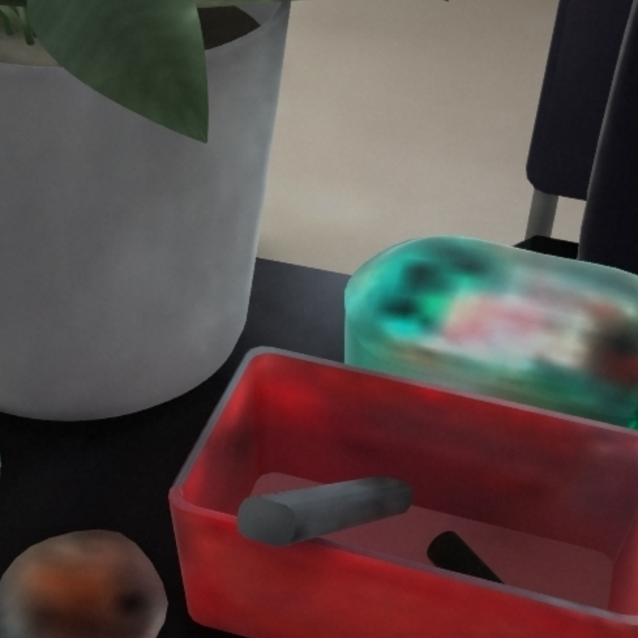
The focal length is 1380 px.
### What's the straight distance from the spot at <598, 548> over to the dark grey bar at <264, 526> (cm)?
15.6 cm

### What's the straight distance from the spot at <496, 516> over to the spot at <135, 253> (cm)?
15.5 cm

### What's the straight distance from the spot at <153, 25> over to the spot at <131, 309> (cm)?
16.9 cm

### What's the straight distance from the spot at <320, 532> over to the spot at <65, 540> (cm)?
11.3 cm

